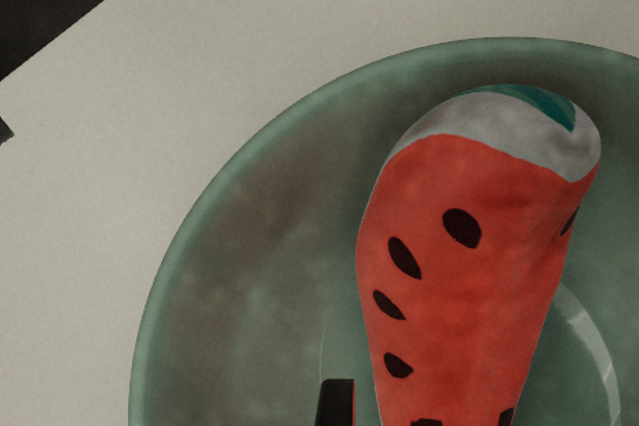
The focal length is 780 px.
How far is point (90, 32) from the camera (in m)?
0.266
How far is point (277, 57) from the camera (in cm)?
26.3
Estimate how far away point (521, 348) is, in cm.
20.4
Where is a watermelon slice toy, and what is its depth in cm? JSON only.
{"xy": [484, 224], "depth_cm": 16.2}
